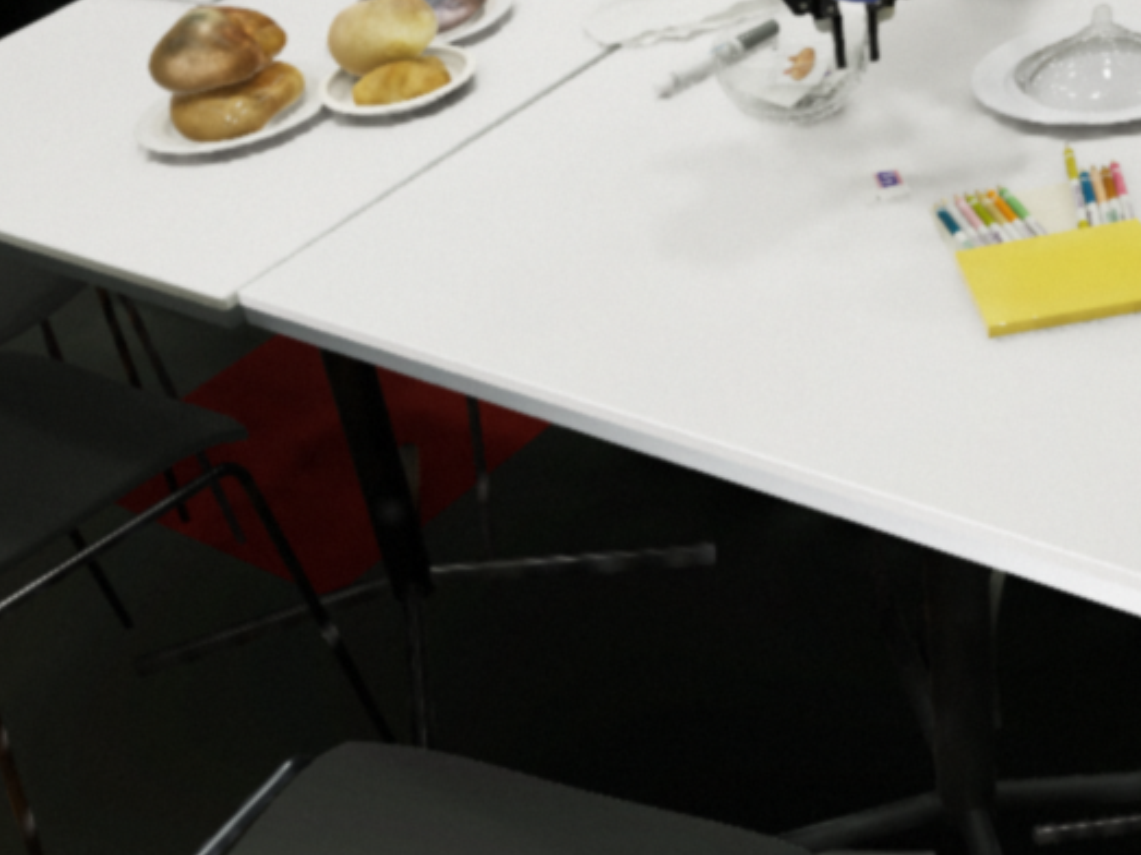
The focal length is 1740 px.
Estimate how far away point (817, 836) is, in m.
1.693
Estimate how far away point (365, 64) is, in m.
1.545
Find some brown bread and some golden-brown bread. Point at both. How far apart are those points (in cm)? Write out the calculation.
Brown bread: at (225, 33), depth ≈ 153.1 cm
Golden-brown bread: at (280, 90), depth ≈ 156.1 cm
Gap in the image plane ≈ 6.0 cm
Depth gap = 156.1 − 153.1 = 3.0 cm
Distance = √(gap in the image plane² + depth gap²) = √(6.0² + 3.0²) = 6.7 cm
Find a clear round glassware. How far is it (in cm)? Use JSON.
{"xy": [1059, 68], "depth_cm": 128.8}
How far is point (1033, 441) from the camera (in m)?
0.975
